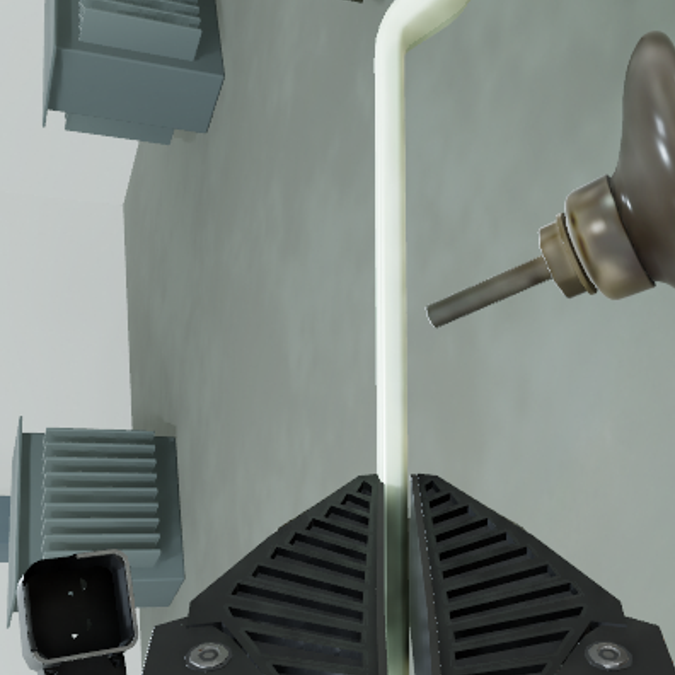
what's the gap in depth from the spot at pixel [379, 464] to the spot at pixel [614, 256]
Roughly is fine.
8 inches
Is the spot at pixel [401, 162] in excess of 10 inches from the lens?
no
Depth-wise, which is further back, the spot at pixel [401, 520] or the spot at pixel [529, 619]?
the spot at pixel [401, 520]
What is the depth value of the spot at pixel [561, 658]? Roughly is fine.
5 inches
